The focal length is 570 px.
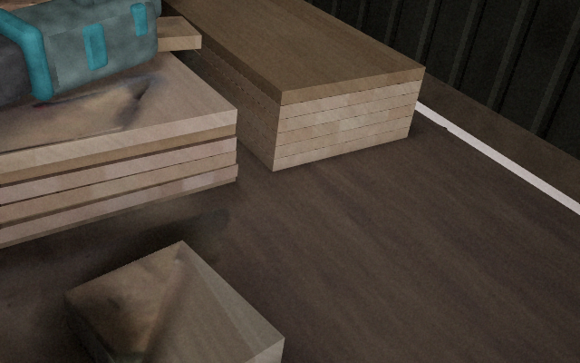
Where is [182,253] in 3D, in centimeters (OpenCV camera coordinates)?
(-9.9, 6.7, 52.5)

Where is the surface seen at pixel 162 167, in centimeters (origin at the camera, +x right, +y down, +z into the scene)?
(-13.0, -1.4, 58.2)

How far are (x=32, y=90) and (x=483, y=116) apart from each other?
101.3cm

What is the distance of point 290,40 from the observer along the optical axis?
815 mm

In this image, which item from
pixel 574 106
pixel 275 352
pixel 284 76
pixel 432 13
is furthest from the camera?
pixel 432 13

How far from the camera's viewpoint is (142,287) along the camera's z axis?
1.590ft

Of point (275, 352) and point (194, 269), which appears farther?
point (194, 269)

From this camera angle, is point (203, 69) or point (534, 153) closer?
point (203, 69)

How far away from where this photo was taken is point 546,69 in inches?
46.12

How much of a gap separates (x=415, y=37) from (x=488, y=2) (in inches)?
9.30

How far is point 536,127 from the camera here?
122.7 cm

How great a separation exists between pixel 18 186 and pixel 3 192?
13mm

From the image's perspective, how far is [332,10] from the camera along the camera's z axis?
1725mm

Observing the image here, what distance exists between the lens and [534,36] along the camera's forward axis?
1180 millimetres

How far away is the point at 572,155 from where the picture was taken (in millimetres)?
1165

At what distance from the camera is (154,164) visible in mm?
573

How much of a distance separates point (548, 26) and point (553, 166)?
28.3 centimetres
